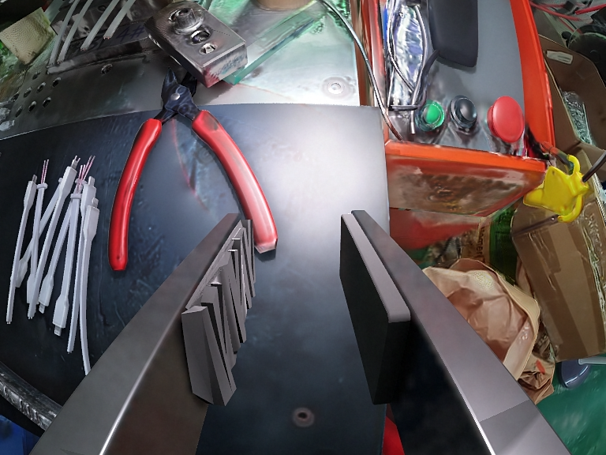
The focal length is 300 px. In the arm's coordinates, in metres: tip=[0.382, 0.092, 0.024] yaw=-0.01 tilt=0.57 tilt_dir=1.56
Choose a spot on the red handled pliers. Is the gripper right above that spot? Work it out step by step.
Red handled pliers: pixel (147, 137)
Going straight down, the gripper lands at: (299, 273)
Offset right in the image ≈ -0.100 m
Offset up in the image ≈ 0.090 m
Image right, in the arm's axes = (cos(yaw), sin(yaw)) = (cos(-0.01), sin(-0.01)) = (1.000, -0.010)
Image up, in the arm's axes = (-sin(yaw), cos(yaw)) = (0.010, 1.000)
Move = offset right * image right + offset up * image up = -0.100 * (1.000, -0.010) + 0.090 * (0.010, 1.000) = (-0.099, 0.091) m
Goal = tip + move = (0.382, 0.092) + (-0.099, 0.091) = (0.283, 0.183) m
Length of the move = sqrt((-0.099)^2 + 0.091^2) = 0.134 m
Lined up (within 0.02 m)? 0.134 >= 0.02, so no
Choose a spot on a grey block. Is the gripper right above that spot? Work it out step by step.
Grey block: pixel (193, 35)
Going straight down, the gripper lands at: (299, 273)
Offset right in the image ≈ -0.071 m
Offset up in the image ≈ 0.161 m
Image right, in the arm's axes = (cos(yaw), sin(yaw)) = (cos(-0.01), sin(-0.01)) = (1.000, -0.010)
Image up, in the arm's axes = (-sin(yaw), cos(yaw)) = (0.010, 1.000)
Move = offset right * image right + offset up * image up = -0.071 * (1.000, -0.010) + 0.161 * (0.010, 1.000) = (-0.069, 0.162) m
Goal = tip + move = (0.382, 0.092) + (-0.069, 0.162) = (0.313, 0.254) m
Length of the move = sqrt((-0.069)^2 + 0.162^2) = 0.176 m
Lined up (within 0.02 m)? 0.176 >= 0.02, so no
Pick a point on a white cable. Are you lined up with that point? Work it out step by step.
White cable: pixel (65, 183)
Going straight down, the gripper lands at: (299, 273)
Offset right in the image ≈ -0.165 m
Offset up in the image ≈ 0.059 m
Image right, in the arm's axes = (cos(yaw), sin(yaw)) = (cos(-0.01), sin(-0.01)) = (1.000, -0.010)
Image up, in the arm's axes = (-sin(yaw), cos(yaw)) = (0.010, 1.000)
Move = offset right * image right + offset up * image up = -0.165 * (1.000, -0.010) + 0.059 * (0.010, 1.000) = (-0.164, 0.061) m
Goal = tip + move = (0.382, 0.092) + (-0.164, 0.061) = (0.218, 0.153) m
Length of the move = sqrt((-0.164)^2 + 0.061^2) = 0.175 m
Lined up (within 0.02 m)? 0.175 >= 0.02, so no
